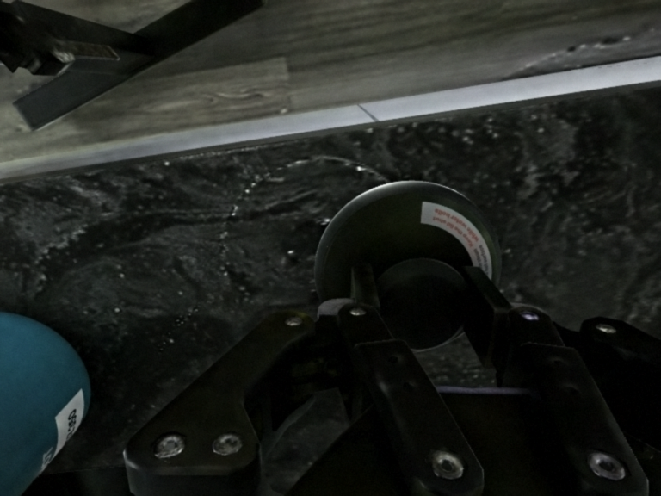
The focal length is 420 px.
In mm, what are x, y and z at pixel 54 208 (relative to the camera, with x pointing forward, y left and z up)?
(210, 137, 19)

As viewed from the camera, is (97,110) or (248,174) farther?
(97,110)

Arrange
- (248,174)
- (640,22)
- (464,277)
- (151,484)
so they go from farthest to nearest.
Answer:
(640,22) → (248,174) → (464,277) → (151,484)

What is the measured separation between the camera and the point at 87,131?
3.420 ft

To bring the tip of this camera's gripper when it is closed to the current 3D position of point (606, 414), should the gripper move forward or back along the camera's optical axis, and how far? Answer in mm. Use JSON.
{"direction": "back", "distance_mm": 90}

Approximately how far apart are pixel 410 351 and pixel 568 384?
3.2cm

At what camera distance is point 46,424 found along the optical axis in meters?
0.198

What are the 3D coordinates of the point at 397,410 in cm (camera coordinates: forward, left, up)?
(7.8, -1.2, -3.0)

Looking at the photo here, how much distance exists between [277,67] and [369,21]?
230 millimetres

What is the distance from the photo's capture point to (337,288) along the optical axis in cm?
17.9

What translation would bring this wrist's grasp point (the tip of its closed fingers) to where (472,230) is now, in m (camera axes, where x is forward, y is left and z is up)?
(0.001, -0.023, 0.022)

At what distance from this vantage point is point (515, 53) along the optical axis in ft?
3.133

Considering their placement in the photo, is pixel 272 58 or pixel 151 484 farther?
pixel 272 58

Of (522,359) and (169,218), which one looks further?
(169,218)

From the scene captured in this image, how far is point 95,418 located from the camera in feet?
0.835

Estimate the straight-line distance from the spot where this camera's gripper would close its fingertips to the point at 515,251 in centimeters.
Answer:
7.3

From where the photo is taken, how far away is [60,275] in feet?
0.729

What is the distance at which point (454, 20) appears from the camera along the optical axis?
93.6cm

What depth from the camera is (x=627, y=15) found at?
3.028 ft

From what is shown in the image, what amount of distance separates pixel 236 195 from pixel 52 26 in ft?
1.158

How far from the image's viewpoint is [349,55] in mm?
966

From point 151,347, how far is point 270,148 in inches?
5.13

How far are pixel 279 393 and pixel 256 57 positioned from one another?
99.0cm

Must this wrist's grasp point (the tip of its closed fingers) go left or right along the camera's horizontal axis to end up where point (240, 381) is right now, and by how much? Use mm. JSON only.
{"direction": "left", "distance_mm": 53}

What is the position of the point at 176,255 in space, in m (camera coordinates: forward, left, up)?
(0.216, 0.078, -0.004)

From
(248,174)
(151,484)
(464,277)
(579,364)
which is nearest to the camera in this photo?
(151,484)

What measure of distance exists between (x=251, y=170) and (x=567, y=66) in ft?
3.363
